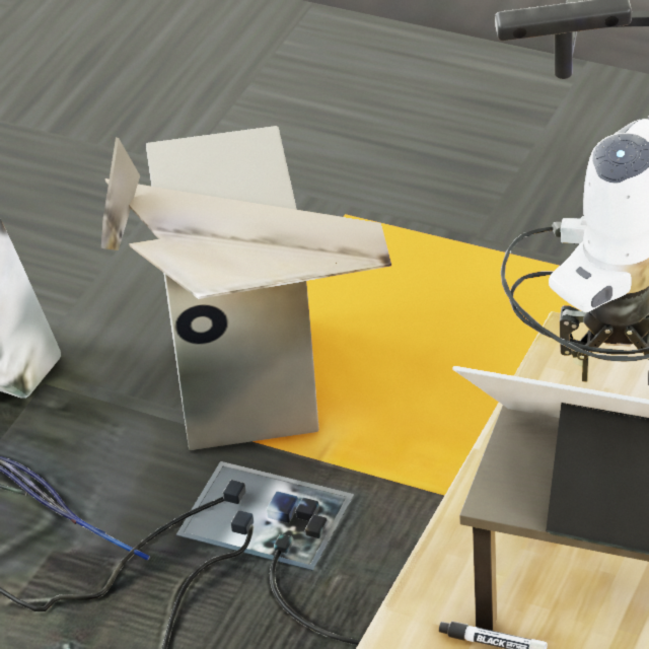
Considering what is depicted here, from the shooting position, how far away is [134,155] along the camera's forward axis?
4588 millimetres

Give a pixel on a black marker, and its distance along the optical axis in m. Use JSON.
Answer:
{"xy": [482, 638], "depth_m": 2.647}

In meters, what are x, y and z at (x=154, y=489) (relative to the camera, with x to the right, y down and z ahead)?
(-0.282, 0.274, 3.908)

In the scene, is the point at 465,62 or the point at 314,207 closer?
the point at 314,207

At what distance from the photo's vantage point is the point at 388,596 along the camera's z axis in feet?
8.928

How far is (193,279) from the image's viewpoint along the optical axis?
11.902ft

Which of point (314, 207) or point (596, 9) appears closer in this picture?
point (596, 9)

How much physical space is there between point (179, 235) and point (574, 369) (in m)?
0.928

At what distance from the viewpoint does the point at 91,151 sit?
4.607 m

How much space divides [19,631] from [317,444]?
60.6 cm

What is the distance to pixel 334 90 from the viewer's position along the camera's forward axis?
15.433ft

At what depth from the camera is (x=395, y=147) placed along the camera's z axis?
455.3 cm

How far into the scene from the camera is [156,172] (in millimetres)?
3840

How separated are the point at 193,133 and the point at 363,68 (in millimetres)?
386

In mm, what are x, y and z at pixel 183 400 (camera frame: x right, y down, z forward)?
(-234, 125, 3892)

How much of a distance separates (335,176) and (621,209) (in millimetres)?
1881

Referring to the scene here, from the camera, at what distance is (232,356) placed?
3.843m

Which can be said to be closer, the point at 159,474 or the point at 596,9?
the point at 596,9
